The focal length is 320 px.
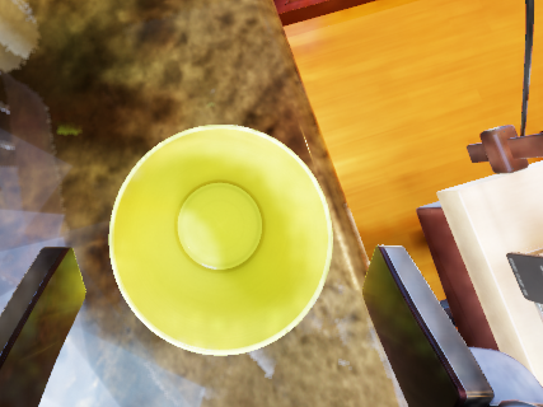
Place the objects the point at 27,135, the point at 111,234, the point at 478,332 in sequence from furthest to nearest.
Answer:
the point at 478,332
the point at 27,135
the point at 111,234

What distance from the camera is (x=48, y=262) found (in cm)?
7.8

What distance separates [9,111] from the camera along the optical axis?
17.2cm

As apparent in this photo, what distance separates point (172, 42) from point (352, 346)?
0.216 metres

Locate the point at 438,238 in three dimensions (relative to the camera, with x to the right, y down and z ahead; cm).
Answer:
(16.6, 2.9, 38.7)

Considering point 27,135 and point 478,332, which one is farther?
point 478,332

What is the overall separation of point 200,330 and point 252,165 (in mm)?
73

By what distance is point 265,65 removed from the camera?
204mm

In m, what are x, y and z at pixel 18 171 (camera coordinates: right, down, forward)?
(-0.159, -0.020, 0.173)

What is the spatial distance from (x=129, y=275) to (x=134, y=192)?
0.029 meters

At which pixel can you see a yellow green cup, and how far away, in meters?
(229, 195), 0.194 meters

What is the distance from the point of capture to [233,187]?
0.194 meters

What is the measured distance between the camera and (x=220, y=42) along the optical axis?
0.198m

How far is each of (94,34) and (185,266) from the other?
0.531 ft

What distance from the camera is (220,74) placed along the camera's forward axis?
0.649 ft

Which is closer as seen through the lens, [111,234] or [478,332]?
[111,234]

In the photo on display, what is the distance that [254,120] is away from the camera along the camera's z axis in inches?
7.93

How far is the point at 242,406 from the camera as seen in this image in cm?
19.6
